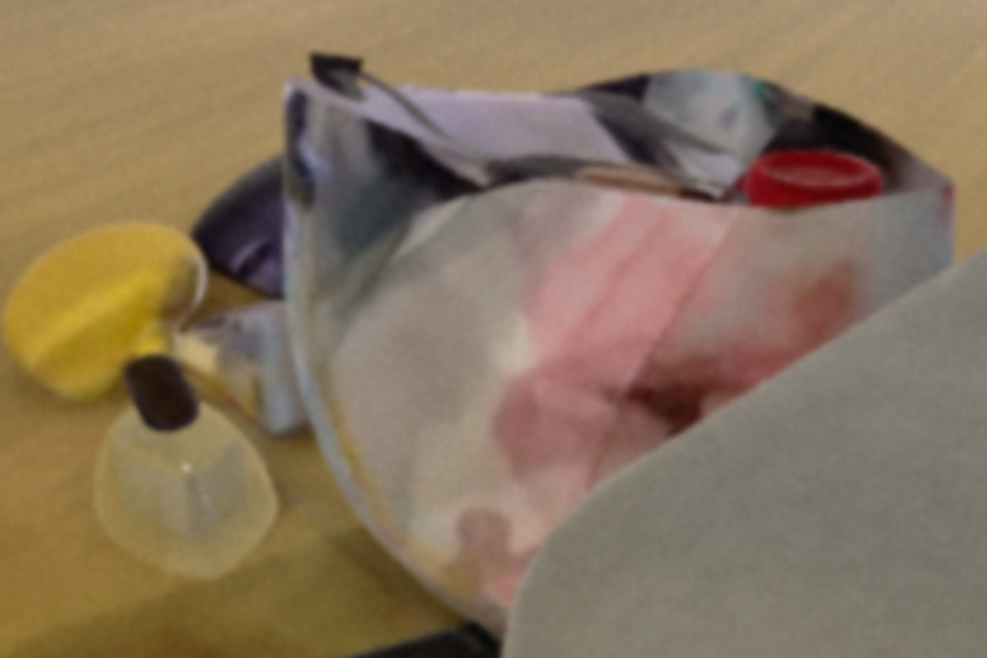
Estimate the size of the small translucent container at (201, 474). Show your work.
Actual size ≈ 7.6 cm
Opposite edges: (117, 420), (241, 556)
Size in the image = sqrt((241 - 117)^2 + (556 - 420)^2) = 184 px
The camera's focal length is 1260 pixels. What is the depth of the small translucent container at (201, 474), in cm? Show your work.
Depth = focal length * actual size / size in the image = 1260 * 7.6 / 184 = 52.0 cm
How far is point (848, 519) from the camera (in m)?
0.171
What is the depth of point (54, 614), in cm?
48.2
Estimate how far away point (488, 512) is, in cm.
39.0
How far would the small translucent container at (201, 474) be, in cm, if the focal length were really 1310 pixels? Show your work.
Depth = focal length * actual size / size in the image = 1310 * 7.6 / 184 = 54.1 cm
